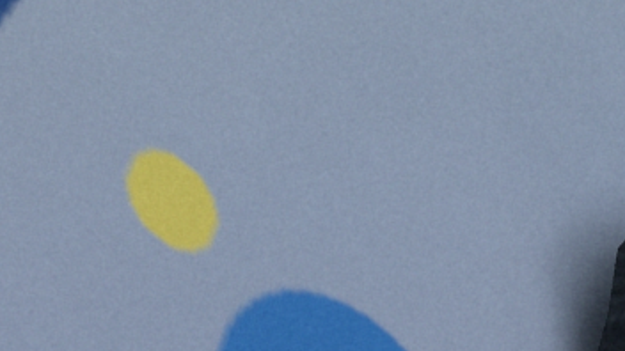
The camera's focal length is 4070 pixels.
Q: In this picture, how far from the camera is point (432, 240)?
A: From the lens, point (432, 240) is about 452 millimetres away.
Q: What is the distance between the camera and point (498, 328)?
A: The distance from the camera to point (498, 328) comes out to 452 millimetres.
Q: what is distance of point (609, 199) to the camera
A: Point (609, 199) is at a depth of 477 millimetres.
Q: For this image, determine the depth of point (100, 107).
A: Looking through the camera, point (100, 107) is about 426 millimetres away.
Q: Are the camera and point (181, 318) less than 300 millimetres apart? Reply YES or NO.
A: NO.
